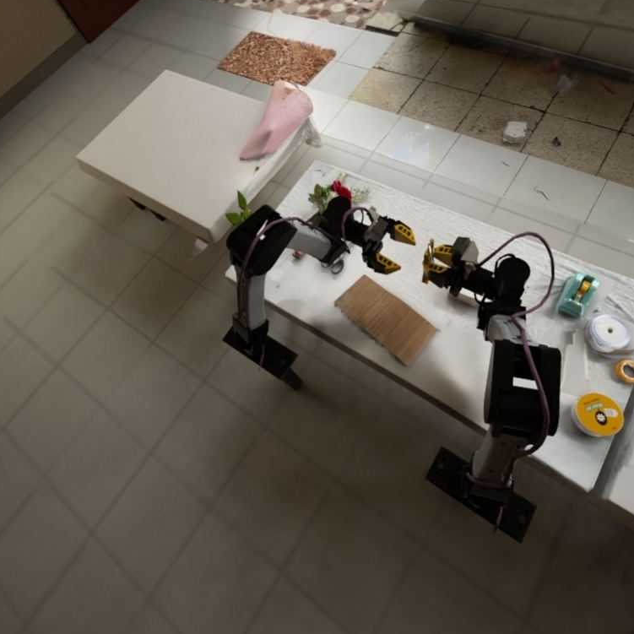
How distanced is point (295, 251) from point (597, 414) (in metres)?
0.84

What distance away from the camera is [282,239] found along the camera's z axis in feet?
2.67

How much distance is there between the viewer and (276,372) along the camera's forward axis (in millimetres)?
1106

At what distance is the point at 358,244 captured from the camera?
3.346 ft

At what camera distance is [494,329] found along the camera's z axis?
786mm

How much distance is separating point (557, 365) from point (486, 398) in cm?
11.1

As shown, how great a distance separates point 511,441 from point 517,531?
0.34 meters

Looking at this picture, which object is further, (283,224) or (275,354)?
(275,354)

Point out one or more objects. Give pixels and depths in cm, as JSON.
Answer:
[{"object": "teal tape dispenser", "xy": [577, 305], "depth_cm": 100.9}, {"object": "white roll", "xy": [607, 327], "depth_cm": 98.9}, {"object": "brown rectangular sheet", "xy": [389, 321], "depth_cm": 111.2}]

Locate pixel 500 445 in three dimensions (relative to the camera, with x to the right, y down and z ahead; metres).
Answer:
(0.288, 0.200, 0.684)

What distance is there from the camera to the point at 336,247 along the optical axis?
1.01 meters

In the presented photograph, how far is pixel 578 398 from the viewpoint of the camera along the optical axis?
0.94 meters

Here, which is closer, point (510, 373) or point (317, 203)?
point (510, 373)

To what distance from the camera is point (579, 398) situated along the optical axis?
94.0cm

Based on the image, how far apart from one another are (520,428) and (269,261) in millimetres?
519

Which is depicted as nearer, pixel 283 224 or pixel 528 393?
pixel 528 393

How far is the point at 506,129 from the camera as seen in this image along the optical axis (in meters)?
1.75

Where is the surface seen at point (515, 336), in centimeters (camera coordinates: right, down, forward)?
(32.1, 3.1, 68.5)
